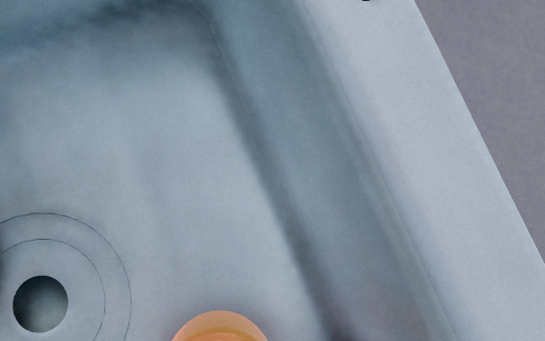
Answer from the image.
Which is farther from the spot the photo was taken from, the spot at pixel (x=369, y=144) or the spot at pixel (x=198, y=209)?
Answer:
I'd go with the spot at pixel (x=198, y=209).
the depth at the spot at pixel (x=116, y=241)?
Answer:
I'd say 11.9 centimeters.
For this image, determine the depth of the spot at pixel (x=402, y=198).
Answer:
It's roughly 8.0 centimeters from the lens.
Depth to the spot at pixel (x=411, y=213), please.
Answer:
Close to 7.9 centimeters.
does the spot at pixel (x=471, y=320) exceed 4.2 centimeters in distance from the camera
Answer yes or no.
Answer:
yes
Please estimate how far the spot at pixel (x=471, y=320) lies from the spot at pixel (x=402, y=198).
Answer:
Best guess: 2.7 centimeters.
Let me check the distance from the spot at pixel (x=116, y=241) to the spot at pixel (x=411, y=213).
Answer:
Roughly 9.2 centimeters.
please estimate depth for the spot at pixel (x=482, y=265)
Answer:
About 7.9 centimeters.
